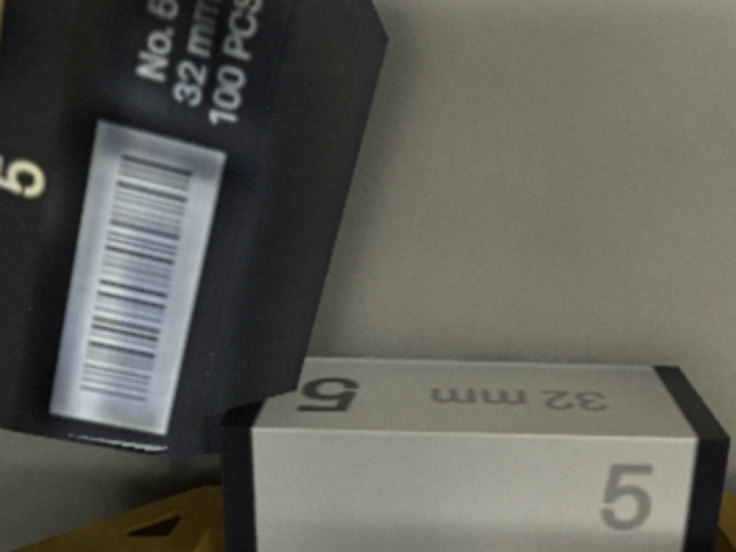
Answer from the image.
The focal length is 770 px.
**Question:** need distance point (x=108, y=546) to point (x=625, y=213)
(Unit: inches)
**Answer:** 2.5 in

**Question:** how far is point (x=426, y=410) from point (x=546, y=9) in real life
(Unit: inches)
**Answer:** 1.7 in

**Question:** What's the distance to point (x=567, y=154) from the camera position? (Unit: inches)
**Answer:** 3.3 in

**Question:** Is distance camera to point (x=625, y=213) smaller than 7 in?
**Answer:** yes

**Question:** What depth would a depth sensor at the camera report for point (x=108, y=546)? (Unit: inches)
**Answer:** 3.1 in

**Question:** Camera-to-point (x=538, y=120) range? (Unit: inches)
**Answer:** 3.3 in

